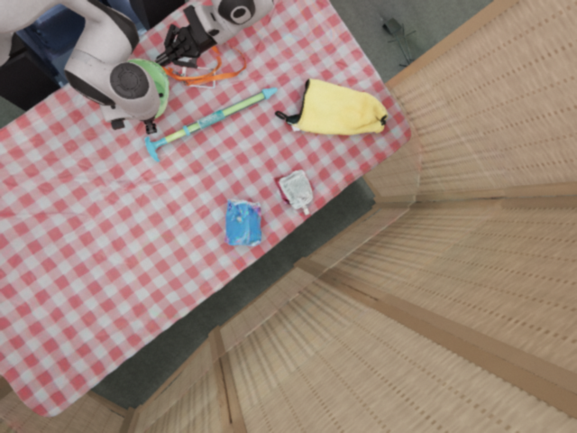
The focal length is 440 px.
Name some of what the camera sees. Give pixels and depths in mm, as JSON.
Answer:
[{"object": "orange lanyard", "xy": [199, 75], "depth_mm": 1273}, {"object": "blue plastic pack", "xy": [240, 225], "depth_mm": 1226}, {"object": "toy water gun", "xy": [185, 131], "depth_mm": 1236}, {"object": "yellow cloth", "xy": [318, 101], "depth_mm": 1310}]

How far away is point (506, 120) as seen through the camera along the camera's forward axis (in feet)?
3.57

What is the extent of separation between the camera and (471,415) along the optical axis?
2.144ft

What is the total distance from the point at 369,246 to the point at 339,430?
0.92 meters

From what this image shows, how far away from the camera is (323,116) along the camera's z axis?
1322 millimetres

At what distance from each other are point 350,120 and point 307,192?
0.871ft

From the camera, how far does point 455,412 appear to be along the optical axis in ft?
2.22

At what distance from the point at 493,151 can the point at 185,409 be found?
125.5 centimetres

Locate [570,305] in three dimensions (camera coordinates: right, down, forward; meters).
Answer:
(0.472, 0.149, 0.731)

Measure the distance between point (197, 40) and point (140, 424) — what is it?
1.45 metres

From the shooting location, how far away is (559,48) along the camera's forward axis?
0.84m

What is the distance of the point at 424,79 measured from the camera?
124.7 centimetres

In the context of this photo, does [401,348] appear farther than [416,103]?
No

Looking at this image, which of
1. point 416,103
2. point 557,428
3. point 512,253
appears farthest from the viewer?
point 416,103

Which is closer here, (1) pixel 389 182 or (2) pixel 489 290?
(2) pixel 489 290

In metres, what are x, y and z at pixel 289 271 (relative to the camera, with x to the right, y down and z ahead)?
(0.006, 0.251, 2.009)

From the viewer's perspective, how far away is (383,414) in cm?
77.2

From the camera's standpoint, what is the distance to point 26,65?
4.050 ft
